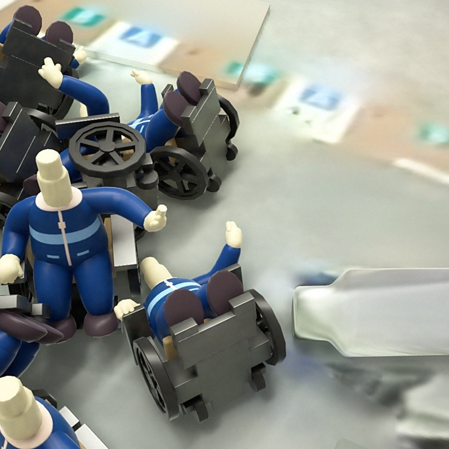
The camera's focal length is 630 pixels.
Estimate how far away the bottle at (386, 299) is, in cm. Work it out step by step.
Actual span ≈ 2.9 cm
Edges: (386, 268), (388, 355)
Span in the image = sqrt((388 - 386)^2 + (355 - 268)^2) = 87 px
Depth = focal length * actual span / span in the image = 630 * 2.9 / 87 = 21.0 cm
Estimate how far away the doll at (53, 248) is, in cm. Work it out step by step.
Actual span ≈ 4.7 cm
Edges: (4, 224), (141, 291)
Span in the image = sqrt((141 - 4)^2 + (291 - 224)^2) = 153 px
Depth = focal length * actual span / span in the image = 630 * 4.7 / 153 = 19.4 cm
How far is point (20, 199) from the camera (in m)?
0.221
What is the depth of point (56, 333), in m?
0.181
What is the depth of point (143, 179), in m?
0.217
